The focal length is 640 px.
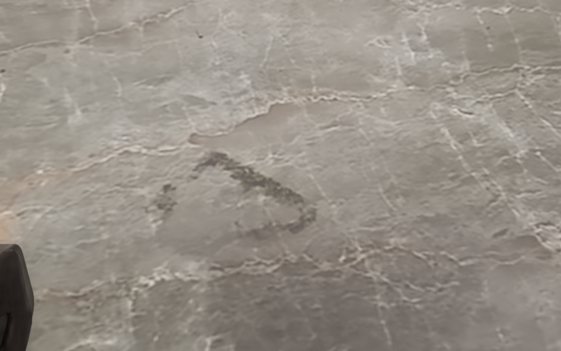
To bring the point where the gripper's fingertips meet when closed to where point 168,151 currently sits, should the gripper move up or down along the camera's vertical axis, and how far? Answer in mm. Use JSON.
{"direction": "up", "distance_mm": 25}

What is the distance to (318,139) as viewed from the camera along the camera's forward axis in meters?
0.21

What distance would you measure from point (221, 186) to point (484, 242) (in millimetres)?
83

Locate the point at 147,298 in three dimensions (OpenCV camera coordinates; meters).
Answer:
(-0.038, 0.035, 0.179)

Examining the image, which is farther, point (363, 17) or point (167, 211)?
point (363, 17)

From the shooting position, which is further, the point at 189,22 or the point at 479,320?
the point at 189,22

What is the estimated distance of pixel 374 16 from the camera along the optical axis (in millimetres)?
249

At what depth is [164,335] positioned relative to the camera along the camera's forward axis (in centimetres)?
17.3

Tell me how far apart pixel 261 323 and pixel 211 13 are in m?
0.12

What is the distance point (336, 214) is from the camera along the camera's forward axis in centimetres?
19.8

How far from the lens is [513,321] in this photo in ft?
0.60

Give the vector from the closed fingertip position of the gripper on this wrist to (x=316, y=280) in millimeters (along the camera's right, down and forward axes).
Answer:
(7, 13, 79)

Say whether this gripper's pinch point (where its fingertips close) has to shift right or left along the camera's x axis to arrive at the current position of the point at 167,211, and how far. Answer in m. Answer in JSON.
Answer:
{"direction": "left", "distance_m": 0.038}

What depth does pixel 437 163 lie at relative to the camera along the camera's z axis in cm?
21.1

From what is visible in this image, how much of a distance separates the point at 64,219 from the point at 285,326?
0.07 m

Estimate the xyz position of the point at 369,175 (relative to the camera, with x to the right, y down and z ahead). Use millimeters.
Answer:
(29, 0, 207)

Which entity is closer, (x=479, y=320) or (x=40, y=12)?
(x=479, y=320)

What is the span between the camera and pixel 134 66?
0.745 feet

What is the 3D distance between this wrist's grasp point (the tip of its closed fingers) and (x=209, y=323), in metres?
0.08

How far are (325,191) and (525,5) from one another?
4.95 inches

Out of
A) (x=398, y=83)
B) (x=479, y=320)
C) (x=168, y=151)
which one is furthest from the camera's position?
(x=398, y=83)

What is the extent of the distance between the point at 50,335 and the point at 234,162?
0.248 ft

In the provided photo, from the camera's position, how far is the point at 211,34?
238 millimetres

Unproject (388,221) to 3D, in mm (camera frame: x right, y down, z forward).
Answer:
(34, 14, 198)

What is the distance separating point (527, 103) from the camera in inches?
8.98

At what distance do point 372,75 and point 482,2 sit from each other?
6.4 centimetres

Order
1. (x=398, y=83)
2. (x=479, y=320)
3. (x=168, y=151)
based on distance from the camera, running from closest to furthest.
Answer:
(x=479, y=320)
(x=168, y=151)
(x=398, y=83)
